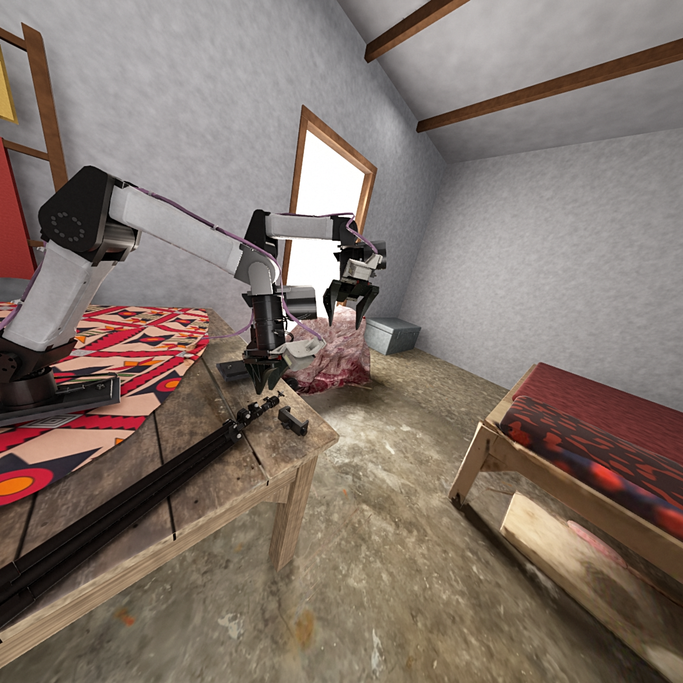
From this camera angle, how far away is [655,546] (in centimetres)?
60.3

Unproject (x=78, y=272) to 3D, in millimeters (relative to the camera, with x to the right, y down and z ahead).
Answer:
(-415, -109, 326)

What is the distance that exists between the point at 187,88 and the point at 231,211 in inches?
22.06

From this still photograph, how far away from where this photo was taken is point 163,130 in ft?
3.641

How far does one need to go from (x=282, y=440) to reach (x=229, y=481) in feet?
0.428

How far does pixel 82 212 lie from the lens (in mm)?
288

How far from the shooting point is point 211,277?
151.7 cm

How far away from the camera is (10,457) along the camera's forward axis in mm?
333

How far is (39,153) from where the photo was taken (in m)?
0.830

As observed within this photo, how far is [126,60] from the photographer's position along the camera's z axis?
96.0 cm

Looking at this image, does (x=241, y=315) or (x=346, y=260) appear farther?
(x=241, y=315)

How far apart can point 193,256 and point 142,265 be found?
278mm

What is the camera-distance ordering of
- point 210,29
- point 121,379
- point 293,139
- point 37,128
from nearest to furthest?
1. point 121,379
2. point 37,128
3. point 210,29
4. point 293,139

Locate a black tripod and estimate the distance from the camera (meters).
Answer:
(50, 558), 0.239 meters

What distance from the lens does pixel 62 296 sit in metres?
0.337

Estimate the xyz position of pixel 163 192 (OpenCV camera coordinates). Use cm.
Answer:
(-103.0, -86.0, 119.8)

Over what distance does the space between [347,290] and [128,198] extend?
0.413 m

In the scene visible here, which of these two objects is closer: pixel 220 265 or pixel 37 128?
pixel 220 265
